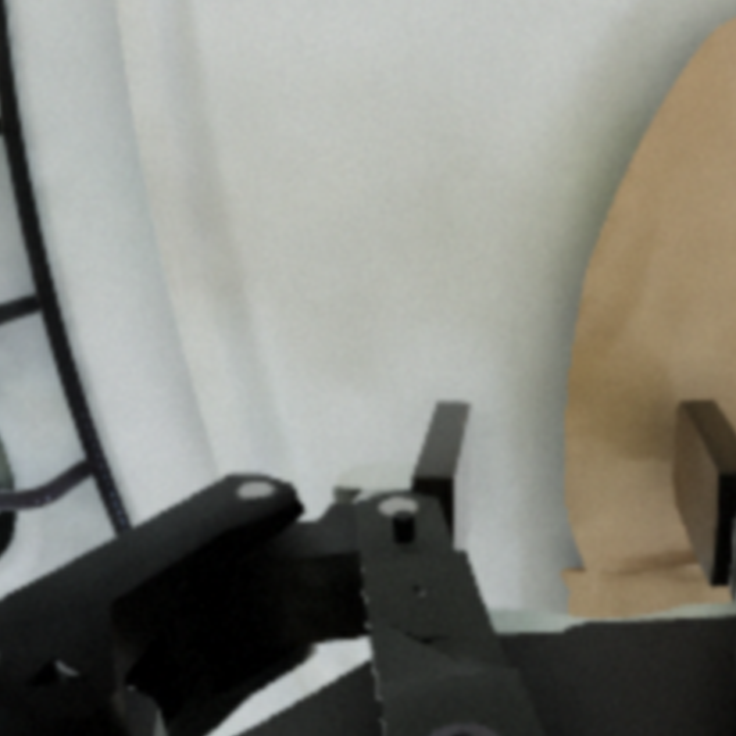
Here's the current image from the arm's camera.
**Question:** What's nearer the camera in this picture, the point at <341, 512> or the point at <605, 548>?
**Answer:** point at <341, 512>

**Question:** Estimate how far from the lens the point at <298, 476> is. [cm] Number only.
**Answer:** 19.5

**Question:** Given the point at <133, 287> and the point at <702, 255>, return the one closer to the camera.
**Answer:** point at <702, 255>

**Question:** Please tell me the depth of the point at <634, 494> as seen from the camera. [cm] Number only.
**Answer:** 15.9

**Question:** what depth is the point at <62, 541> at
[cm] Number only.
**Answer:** 30.5

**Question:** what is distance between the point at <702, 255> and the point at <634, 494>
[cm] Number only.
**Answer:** 5.2

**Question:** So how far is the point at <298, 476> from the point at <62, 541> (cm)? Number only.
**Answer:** 16.0

